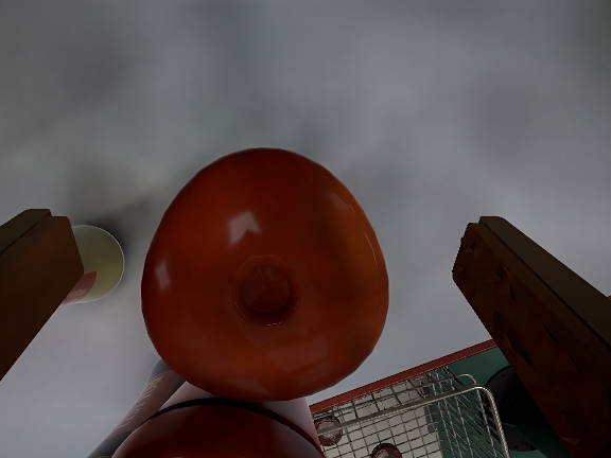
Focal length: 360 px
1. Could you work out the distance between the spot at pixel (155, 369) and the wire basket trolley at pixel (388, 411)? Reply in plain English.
The distance from the spot at pixel (155, 369) to the wire basket trolley at pixel (388, 411) is 0.428 m.
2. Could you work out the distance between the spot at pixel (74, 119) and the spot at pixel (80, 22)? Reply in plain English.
The distance from the spot at pixel (74, 119) to the spot at pixel (80, 22) is 0.048 m.
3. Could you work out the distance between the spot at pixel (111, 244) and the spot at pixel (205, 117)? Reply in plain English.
The distance from the spot at pixel (111, 244) to the spot at pixel (205, 117) is 0.078 m.
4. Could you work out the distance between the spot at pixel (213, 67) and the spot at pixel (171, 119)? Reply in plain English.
The distance from the spot at pixel (213, 67) to the spot at pixel (171, 119) is 0.034 m.
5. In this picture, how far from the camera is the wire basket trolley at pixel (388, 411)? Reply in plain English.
The depth of the wire basket trolley at pixel (388, 411) is 0.508 m.
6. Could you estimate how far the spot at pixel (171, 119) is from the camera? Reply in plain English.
The camera is separated from the spot at pixel (171, 119) by 0.182 m.
